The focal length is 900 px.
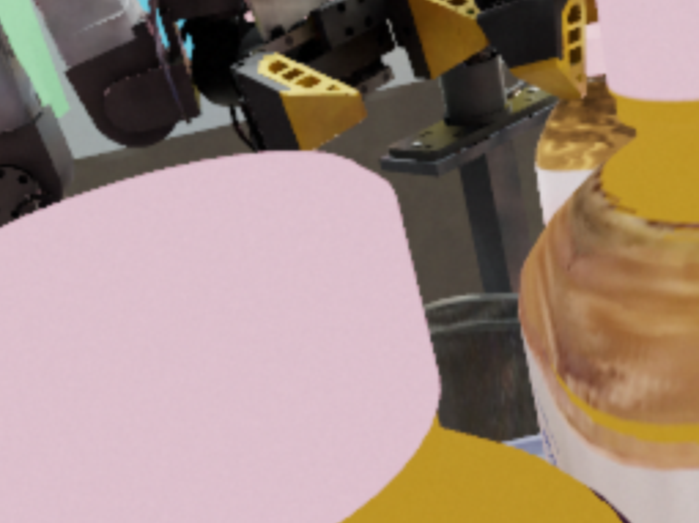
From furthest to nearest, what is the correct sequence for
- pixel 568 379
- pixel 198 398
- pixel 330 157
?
pixel 568 379 → pixel 330 157 → pixel 198 398

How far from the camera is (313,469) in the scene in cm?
6.1

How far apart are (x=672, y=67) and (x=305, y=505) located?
10.3 centimetres

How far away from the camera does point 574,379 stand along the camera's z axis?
14.7cm

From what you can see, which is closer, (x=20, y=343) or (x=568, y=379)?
(x=20, y=343)

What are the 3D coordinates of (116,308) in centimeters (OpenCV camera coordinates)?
(-1.5, 0.3, 5.8)

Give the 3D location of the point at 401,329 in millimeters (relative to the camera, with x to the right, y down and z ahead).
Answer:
(4, 5, 67)

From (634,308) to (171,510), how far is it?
0.327ft

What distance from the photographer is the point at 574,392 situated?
0.483 feet

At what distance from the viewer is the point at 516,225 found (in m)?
0.924

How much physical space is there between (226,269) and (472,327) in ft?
2.387

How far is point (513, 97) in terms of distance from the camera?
934mm

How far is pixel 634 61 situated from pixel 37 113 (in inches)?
20.69

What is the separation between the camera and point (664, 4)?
133mm

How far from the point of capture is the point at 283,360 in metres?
0.058

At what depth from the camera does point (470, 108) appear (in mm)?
861

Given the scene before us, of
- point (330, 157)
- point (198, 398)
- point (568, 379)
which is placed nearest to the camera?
point (198, 398)

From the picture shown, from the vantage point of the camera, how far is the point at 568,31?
1.562 ft

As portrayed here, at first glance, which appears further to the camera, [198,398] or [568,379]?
[568,379]

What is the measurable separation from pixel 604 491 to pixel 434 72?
0.434 metres

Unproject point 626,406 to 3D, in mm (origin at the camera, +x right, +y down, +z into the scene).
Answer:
(43, 23, 137)

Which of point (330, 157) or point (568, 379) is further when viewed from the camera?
point (568, 379)
